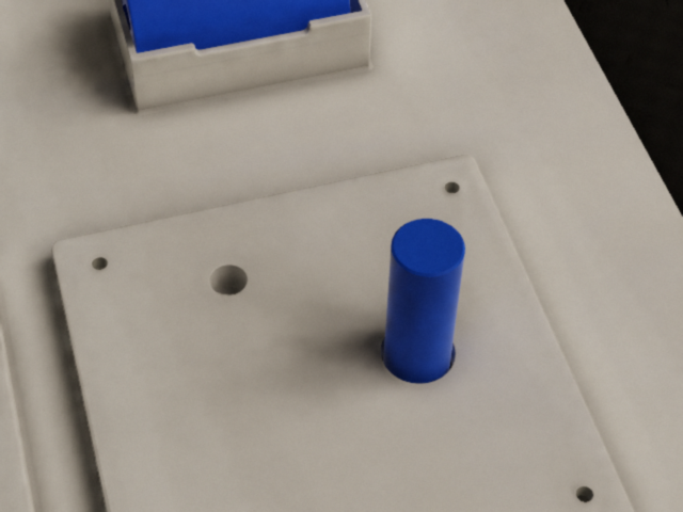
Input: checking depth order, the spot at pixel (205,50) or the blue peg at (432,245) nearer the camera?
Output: the blue peg at (432,245)
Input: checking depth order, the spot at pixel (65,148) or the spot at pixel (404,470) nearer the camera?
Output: the spot at pixel (404,470)
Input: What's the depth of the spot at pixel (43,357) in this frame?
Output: around 349 mm
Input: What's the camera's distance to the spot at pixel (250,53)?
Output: around 392 mm
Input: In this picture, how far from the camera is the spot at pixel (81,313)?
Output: around 347 mm
